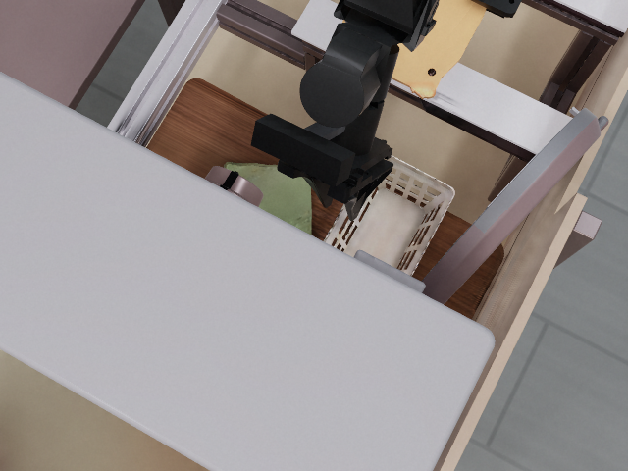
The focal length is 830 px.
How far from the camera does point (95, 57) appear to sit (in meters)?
1.175

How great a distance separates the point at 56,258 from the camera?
48.4 cm

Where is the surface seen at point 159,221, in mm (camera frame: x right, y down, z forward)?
(-91, -8, 488)

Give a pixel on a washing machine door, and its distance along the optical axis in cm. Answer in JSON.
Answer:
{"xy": [469, 242], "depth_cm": 64.1}

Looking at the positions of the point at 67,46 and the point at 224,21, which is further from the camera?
the point at 67,46

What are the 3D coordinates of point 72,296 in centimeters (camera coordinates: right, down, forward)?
(-13.9, 3.5, 47.8)

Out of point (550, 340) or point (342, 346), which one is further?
point (550, 340)

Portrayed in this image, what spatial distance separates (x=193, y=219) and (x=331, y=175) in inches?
9.72

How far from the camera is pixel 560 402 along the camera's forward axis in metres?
1.772

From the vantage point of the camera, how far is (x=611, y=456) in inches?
68.70

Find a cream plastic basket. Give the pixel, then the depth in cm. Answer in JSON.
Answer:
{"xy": [391, 228], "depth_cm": 97.3}

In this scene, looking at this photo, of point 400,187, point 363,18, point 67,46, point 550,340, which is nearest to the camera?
point 363,18

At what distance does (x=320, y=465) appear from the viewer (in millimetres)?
454

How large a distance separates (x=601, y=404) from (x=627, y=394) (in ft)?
0.194

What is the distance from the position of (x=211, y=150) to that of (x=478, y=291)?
1.172 feet

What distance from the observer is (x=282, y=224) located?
48.6 cm

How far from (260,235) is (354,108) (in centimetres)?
24.1

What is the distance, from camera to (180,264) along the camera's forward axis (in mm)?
481

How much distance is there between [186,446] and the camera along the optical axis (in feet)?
1.502
